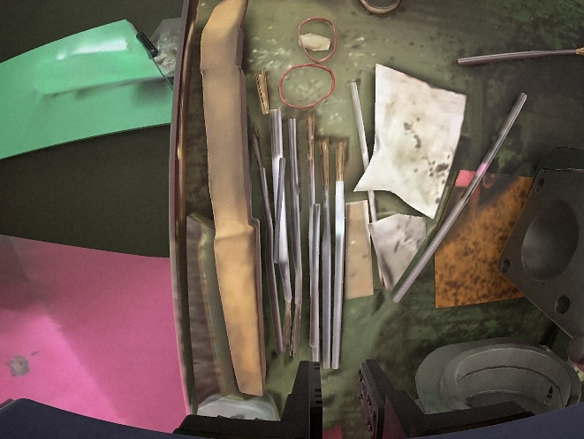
1. From where this photo was taken, how far away is the point at column 266, row 247? Answer in mm.
About 205 mm.
2. depth of the thin grey rod at pixel column 357, row 109
Answer in mm.
About 191 mm.
3. Estimate depth: the grey paper at pixel column 404, row 237. Answer in mm.
About 205 mm.
